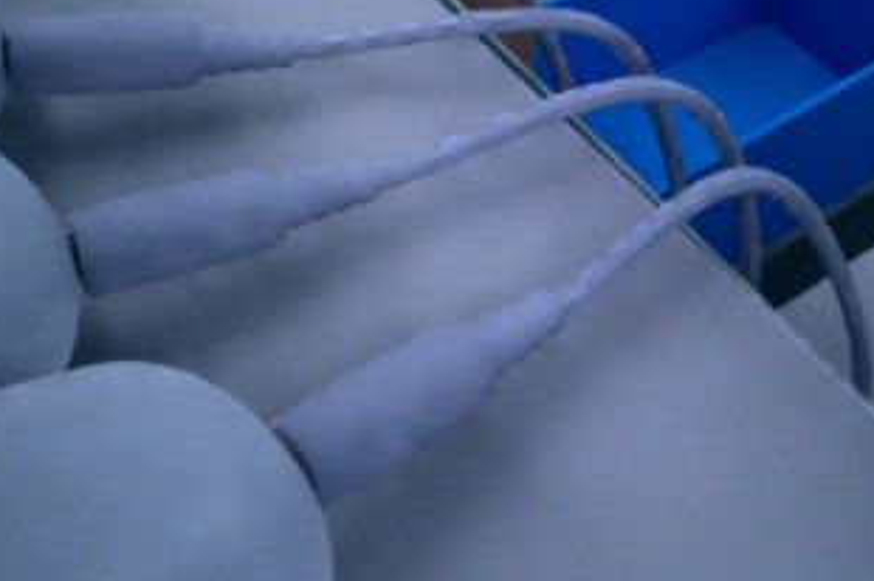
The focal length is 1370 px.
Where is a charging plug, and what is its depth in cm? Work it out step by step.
Pixel: (334, 452)
Edges: (403, 344), (453, 425)
Span in the image = √((453 − 403)² + (425 − 344)²) = 95 px
Real span ≈ 1.0 cm
Distance from the camera = focal length × real span ÷ span in the image = 1370 × 1.0 ÷ 95 = 14.4 cm
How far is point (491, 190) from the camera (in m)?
0.19
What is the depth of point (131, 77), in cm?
18.6
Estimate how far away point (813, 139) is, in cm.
107.5
